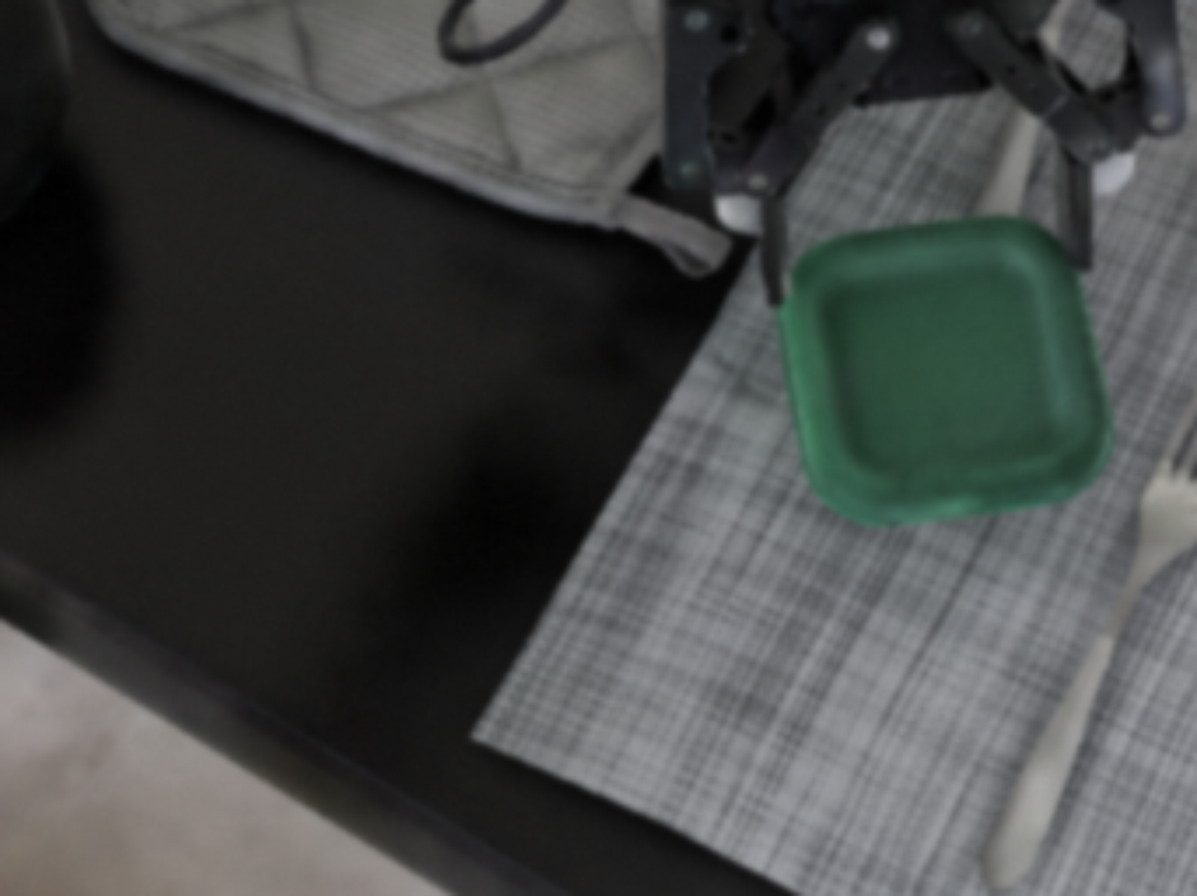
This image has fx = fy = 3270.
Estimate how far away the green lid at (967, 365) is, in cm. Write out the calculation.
Physical size ≈ 9.0 cm
Edges: (791, 395), (1098, 344)
Size in the image = sqrt((1098 - 791)^2 + (395 - 344)^2) = 311 px
Depth = focal length * physical size / size in the image = 3270 * 9.0 / 311 = 94.6 cm
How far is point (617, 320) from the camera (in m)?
1.014
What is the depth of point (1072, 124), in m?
0.922
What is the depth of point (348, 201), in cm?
104.0
